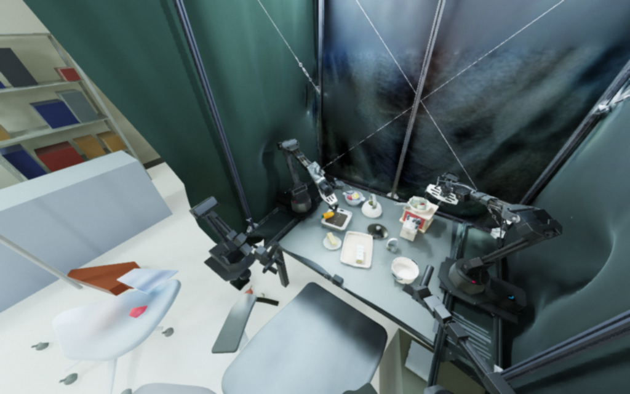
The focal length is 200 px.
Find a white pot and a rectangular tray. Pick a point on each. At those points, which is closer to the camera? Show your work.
White pot: pixel (402, 265), depth ≈ 100.4 cm
Rectangular tray: pixel (350, 245), depth ≈ 111.6 cm
Comparison: 100.4 < 111.6
Closer: white pot
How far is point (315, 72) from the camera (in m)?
1.24
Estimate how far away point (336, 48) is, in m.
1.12
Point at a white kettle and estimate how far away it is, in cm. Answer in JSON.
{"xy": [371, 209], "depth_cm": 125.9}
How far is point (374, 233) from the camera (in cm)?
115.0
